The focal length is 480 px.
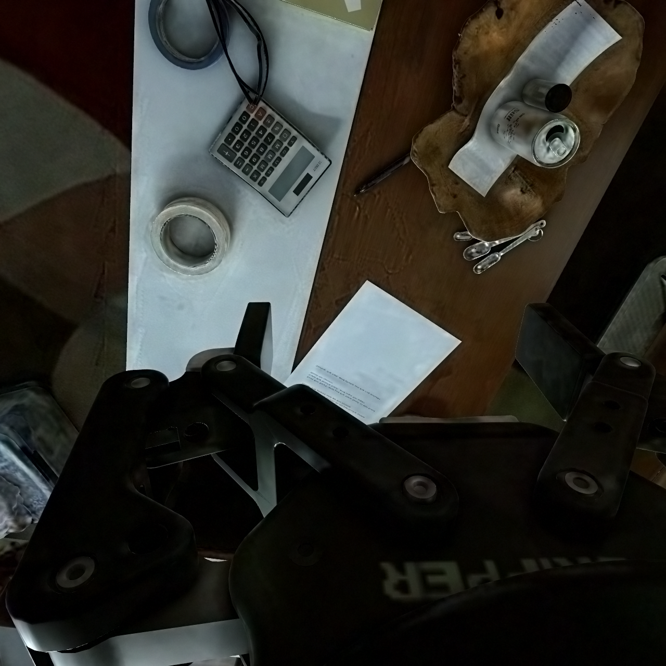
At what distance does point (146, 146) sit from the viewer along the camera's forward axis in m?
0.672

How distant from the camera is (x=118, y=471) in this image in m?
0.082

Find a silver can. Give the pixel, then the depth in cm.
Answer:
(545,129), 51.9 cm

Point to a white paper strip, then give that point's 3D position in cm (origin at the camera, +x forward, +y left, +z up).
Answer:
[574, 39], at (59.3, -30.1, 36.5)

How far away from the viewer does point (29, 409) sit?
4.255 feet

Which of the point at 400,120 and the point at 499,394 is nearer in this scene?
the point at 400,120

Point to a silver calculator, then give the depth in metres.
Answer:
(259, 140), 0.659 metres

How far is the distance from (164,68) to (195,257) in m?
0.261

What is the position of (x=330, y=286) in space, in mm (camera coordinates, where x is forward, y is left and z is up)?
(796, 4, 77)

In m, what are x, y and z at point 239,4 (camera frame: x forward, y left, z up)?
(0.582, 0.114, 0.401)

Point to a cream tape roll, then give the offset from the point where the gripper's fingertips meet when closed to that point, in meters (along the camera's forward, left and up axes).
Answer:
(201, 265), offset (0.551, 0.221, 0.095)

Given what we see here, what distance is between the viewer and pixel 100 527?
0.072m

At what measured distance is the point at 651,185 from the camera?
1.122 m

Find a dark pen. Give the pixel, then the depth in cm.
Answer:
[407,156], 68.0 cm

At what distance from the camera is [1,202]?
43.46 inches

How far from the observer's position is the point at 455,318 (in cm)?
83.4

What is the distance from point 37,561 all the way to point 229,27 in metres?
0.675

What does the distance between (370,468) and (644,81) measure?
79.0cm

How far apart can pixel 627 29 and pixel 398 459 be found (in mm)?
718

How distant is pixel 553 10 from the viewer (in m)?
0.569

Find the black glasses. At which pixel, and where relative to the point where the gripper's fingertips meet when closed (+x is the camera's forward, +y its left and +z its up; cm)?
(248, 18), offset (40.5, 12.3, 37.3)

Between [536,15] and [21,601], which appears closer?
[21,601]

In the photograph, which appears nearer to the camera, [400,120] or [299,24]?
[299,24]
